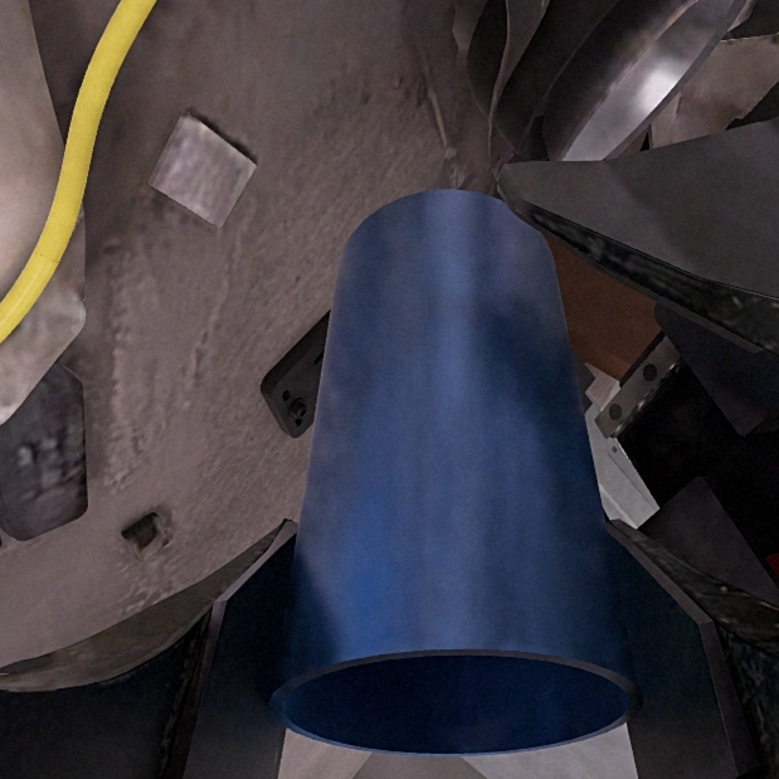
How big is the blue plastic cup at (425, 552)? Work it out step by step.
Physical size ≈ 13.2 cm
Edges: (358, 225), (467, 756)
Apparent size = √((467 - 358)² + (756 - 225)²) = 542 px
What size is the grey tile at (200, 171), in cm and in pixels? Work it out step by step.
Physical size ≈ 3.1 cm
Edges: (181, 203), (221, 138)
Apparent size = √((221 - 181)² + (203 - 138)²) = 76 px
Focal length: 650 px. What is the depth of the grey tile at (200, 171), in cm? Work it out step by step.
Distance from the camera = focal length × physical size / apparent size = 650 × 3.1 / 76 = 26.5 cm
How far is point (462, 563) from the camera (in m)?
0.103
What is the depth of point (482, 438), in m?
0.118
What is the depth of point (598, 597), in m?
0.111
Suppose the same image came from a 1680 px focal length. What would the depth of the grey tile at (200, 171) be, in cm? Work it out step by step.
Distance from the camera = focal length × physical size / apparent size = 1680 × 3.1 / 76 = 68.5 cm
